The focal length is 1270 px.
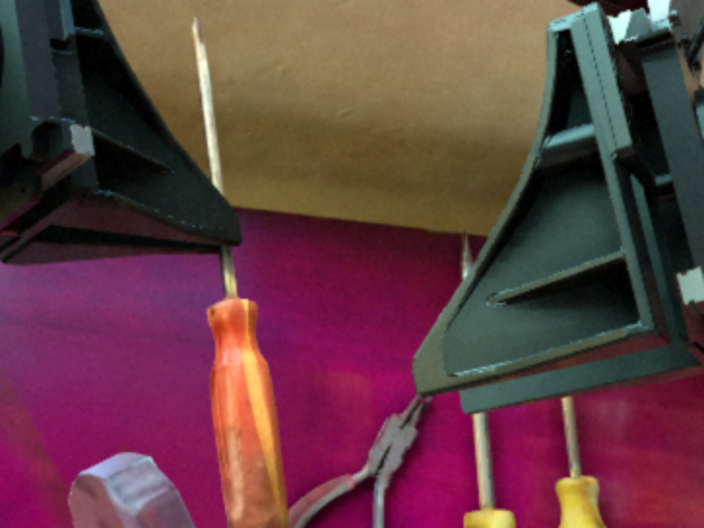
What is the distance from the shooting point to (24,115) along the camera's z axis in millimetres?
357

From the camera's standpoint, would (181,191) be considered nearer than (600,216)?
No

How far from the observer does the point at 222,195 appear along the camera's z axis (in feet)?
1.446

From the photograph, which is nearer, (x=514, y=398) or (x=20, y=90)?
(x=20, y=90)

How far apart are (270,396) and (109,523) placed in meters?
0.126

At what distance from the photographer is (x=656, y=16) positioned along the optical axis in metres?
0.391

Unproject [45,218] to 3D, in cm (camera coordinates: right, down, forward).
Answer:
(-9.2, -1.4, 37.7)

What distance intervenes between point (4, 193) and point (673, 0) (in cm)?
21.2

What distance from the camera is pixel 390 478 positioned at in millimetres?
651

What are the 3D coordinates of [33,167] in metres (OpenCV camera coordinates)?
(-0.091, -0.028, 0.362)

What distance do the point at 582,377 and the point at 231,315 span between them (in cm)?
11.8

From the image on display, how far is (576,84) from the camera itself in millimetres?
392

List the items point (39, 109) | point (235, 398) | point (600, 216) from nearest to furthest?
point (39, 109) → point (600, 216) → point (235, 398)

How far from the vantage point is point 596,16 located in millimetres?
375

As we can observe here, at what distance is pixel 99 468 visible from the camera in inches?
19.91

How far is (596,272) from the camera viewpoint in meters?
0.369

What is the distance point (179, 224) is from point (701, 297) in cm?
16.4
